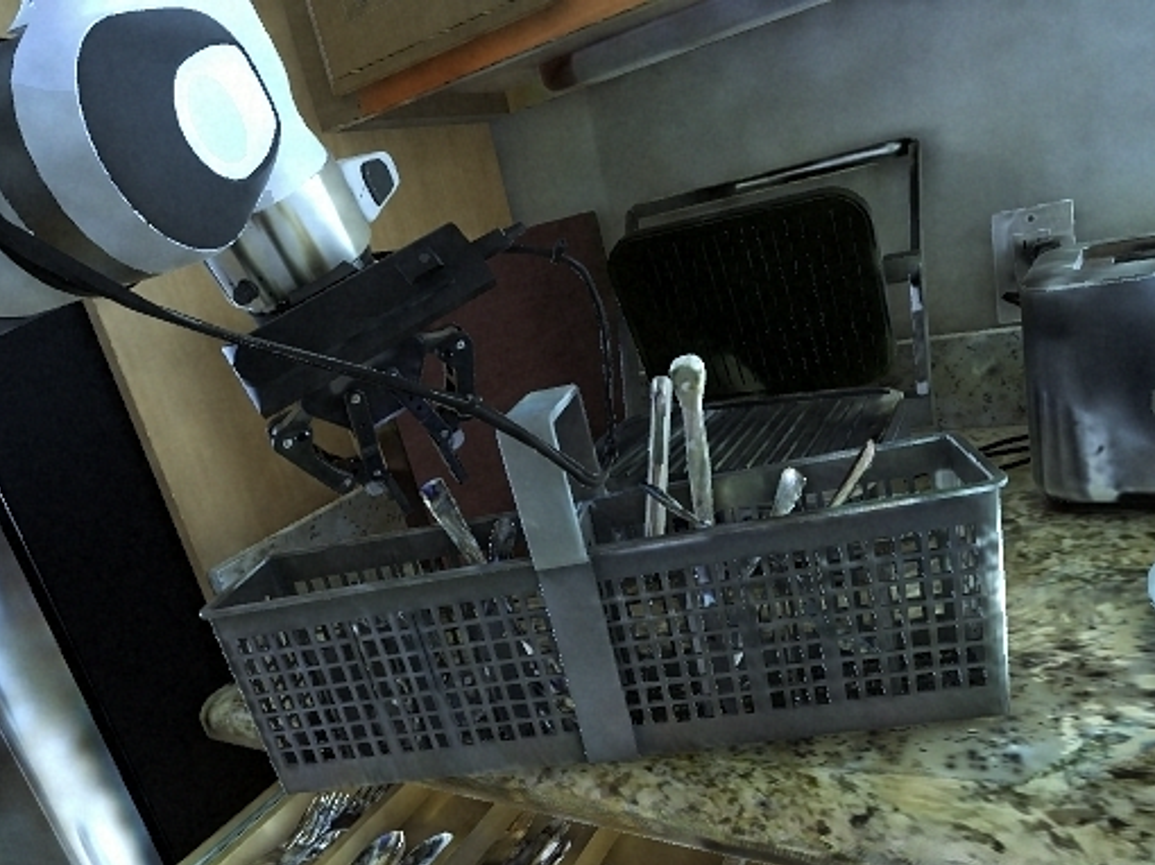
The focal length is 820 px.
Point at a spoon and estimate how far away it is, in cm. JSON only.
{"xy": [383, 863], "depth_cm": 64.1}
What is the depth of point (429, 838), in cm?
65.9
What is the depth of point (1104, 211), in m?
0.80
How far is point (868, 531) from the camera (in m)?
0.44
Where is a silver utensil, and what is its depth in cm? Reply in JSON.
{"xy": [447, 503], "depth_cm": 57.4}
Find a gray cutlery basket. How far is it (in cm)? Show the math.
Position in the image: (574, 607)
Edge pixels: (213, 631), (1002, 550)
Size in the image = √((1002 − 213)² + (631 − 550)²) = 793 px
Real size ≈ 46.8 cm
Distance from the camera = focal length × real size ÷ size in the image = 820 × 46.8 ÷ 793 = 48.4 cm
